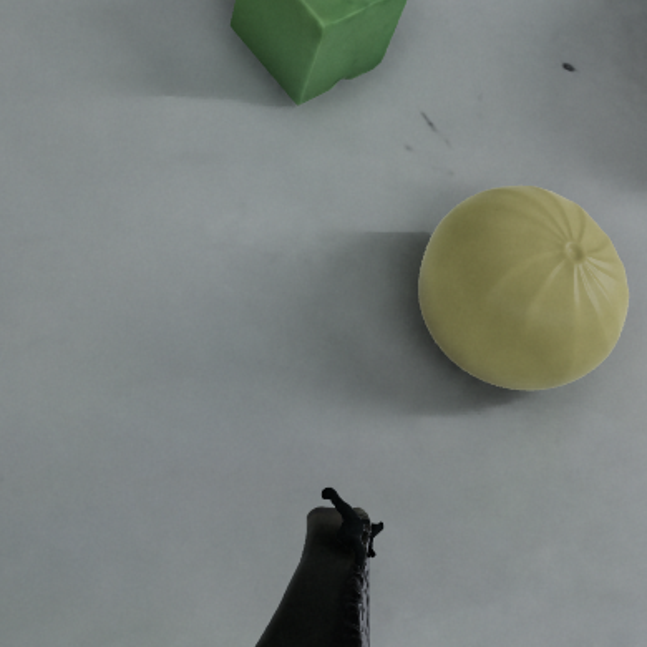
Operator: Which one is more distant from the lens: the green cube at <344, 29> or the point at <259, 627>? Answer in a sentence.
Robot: Given the green cube at <344, 29> and the point at <259, 627>, the farther one from the lens is the green cube at <344, 29>.
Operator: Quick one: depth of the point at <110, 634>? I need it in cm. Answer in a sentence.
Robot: The distance from the camera to the point at <110, 634> is 20.9 cm.
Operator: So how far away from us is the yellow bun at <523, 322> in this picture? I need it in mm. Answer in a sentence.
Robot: The yellow bun at <523, 322> is at a depth of 234 mm.
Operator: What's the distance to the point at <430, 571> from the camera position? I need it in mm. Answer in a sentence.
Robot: Looking through the camera, the point at <430, 571> is about 234 mm away.
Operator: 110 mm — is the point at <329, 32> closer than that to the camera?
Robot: no
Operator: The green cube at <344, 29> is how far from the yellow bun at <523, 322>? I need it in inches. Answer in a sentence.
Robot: The vector from the yellow bun at <523, 322> to the green cube at <344, 29> has a length of 3.8 in.
